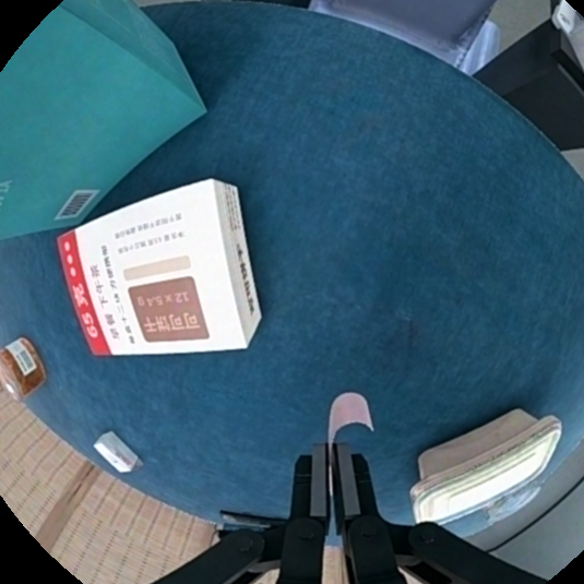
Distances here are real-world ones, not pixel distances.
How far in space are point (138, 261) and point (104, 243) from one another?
0.033 meters

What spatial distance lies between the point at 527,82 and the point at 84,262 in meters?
0.494

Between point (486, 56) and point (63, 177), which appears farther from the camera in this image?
point (486, 56)

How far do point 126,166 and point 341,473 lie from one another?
0.236 meters

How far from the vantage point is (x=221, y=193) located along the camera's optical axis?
13.7cm

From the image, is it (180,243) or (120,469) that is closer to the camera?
(180,243)

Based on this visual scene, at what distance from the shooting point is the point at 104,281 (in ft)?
0.491

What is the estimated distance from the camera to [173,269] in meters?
0.142

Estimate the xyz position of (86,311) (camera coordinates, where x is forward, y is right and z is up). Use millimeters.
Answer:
(161, -161, -17)

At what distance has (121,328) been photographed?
160 mm

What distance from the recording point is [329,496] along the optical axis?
0.230 ft

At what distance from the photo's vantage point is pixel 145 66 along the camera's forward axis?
78mm

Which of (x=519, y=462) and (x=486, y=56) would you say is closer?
(x=519, y=462)

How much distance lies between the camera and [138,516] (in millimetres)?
538

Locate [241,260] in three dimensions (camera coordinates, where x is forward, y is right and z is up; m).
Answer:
(0.166, -0.033, 0.020)

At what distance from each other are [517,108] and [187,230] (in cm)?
44.4

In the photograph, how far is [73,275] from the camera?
153 mm
